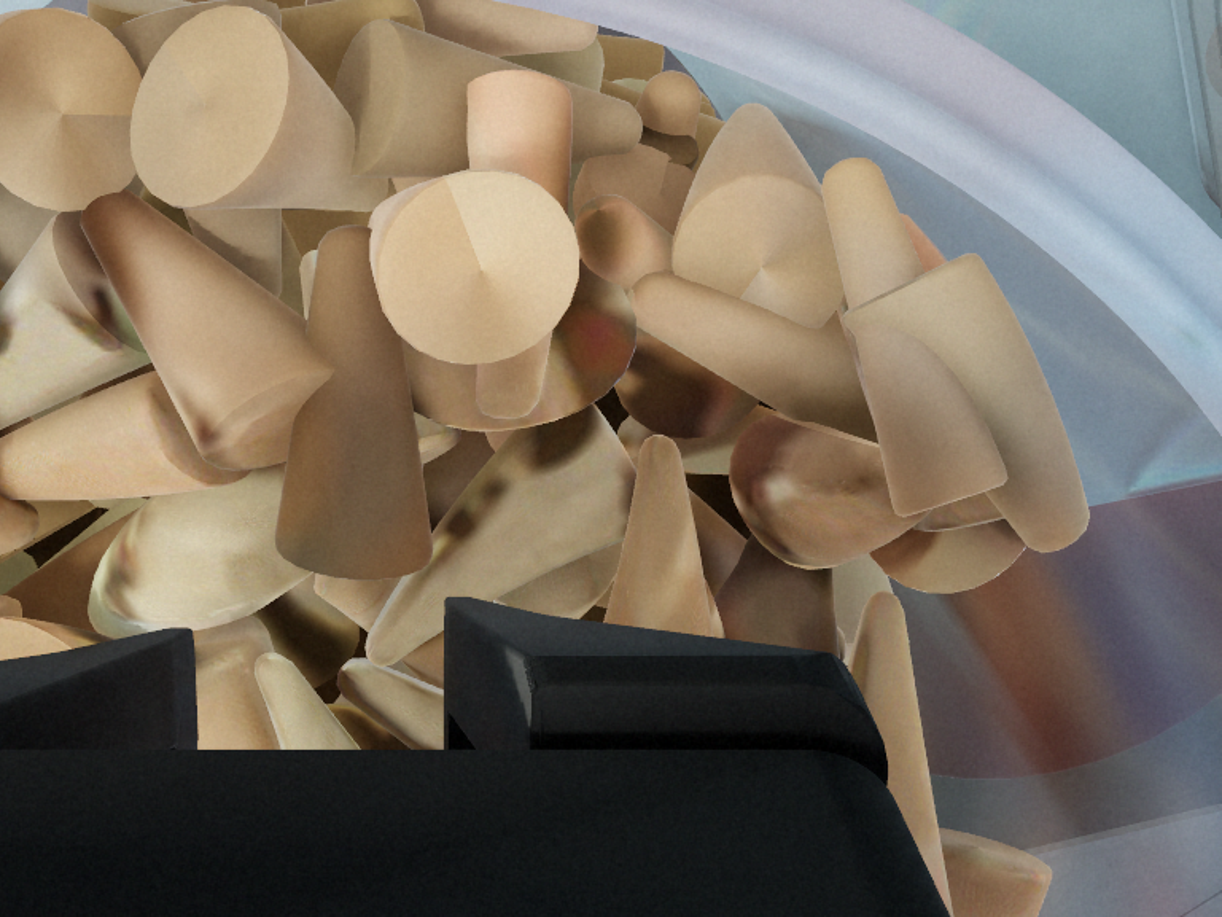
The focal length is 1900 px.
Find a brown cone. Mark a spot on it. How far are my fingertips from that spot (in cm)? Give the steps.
Where the fingertips would meet: at (319, 675), depth ≈ 18.6 cm
Brown cone: at (358, 499), depth ≈ 20.5 cm
Ahead = object depth - fingertip depth = 20.5 - 18.6 = 1.9 cm
Right of the fingertips ≈ 0.3 cm
Down from the fingertips ≈ -1.7 cm
Total distance = sqrt(ahead^2 + right^2 + down^2) = sqrt(1.9^2 + 0.3^2 + (-1.7)^2) = 2.6 cm
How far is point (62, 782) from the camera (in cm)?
10.3
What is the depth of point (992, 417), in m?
0.182
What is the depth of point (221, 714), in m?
0.228
